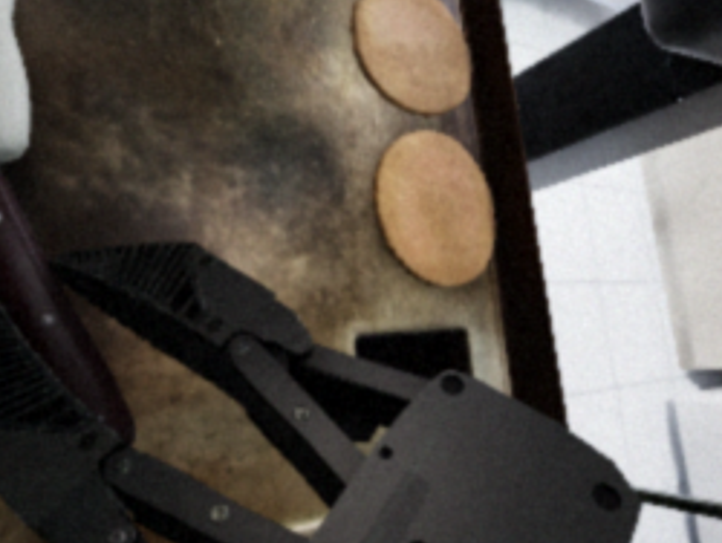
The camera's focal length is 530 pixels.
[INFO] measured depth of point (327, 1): 0.381 metres.
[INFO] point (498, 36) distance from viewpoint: 0.434 metres.
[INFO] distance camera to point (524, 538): 0.101 metres.
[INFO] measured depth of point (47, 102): 0.265 metres.
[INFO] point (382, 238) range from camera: 0.370 metres.
